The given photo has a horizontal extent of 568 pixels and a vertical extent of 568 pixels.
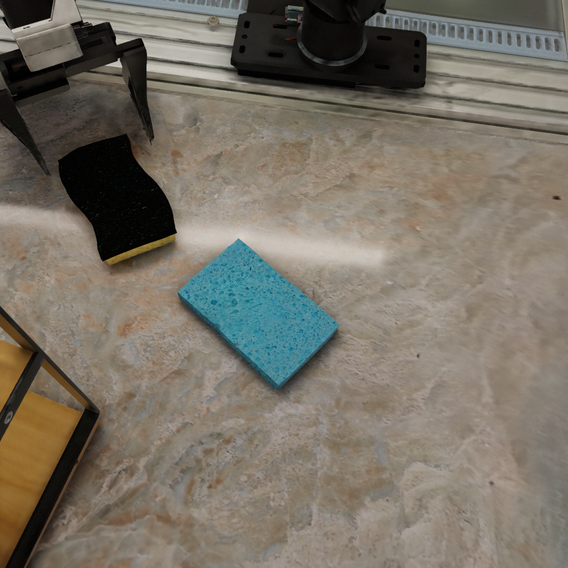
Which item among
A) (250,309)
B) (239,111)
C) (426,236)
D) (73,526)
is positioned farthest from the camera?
(239,111)

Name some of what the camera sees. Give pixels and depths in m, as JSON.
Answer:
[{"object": "blue cleaning sponge", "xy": [249, 287], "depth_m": 0.545}]

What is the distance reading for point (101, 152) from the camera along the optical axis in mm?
579

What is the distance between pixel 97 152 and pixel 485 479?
1.437 ft

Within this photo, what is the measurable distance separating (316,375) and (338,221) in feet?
0.50

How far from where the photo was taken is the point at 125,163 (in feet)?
1.89

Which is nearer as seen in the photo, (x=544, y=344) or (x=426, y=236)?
(x=544, y=344)

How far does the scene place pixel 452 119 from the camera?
0.68m

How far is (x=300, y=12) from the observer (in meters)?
0.67

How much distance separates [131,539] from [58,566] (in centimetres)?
5.4

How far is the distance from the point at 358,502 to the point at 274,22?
0.48 m

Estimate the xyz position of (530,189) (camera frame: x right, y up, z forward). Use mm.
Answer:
(242, 92, 618)

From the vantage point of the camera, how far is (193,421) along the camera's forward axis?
510 millimetres

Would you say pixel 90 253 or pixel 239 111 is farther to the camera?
pixel 239 111

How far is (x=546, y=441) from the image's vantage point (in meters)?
0.52

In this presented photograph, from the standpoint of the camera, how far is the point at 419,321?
0.56 m

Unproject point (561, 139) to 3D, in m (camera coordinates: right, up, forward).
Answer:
(0.290, 0.151, 0.659)

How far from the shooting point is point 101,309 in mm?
545
